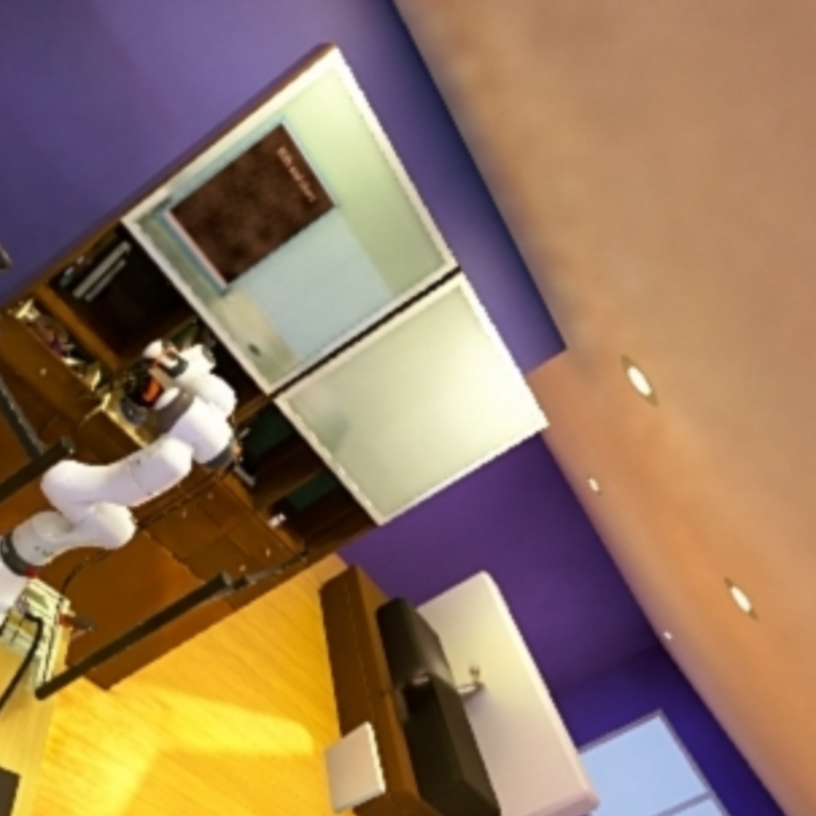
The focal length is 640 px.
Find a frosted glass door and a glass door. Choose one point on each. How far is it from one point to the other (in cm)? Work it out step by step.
Frosted glass door: at (321, 192), depth ~ 185.3 cm
Glass door: at (389, 453), depth ~ 236.3 cm
Difference across the image ~ 79.6 cm
Depth difference = 236.3 - 185.3 = 51.0 cm
Straight-line distance = sqrt(difference across the image**2 + depth difference**2) = sqrt(79.6**2 + 51.0**2) = 94.5 cm
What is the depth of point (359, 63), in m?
2.055
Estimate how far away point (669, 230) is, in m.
1.193
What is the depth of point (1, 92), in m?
1.974
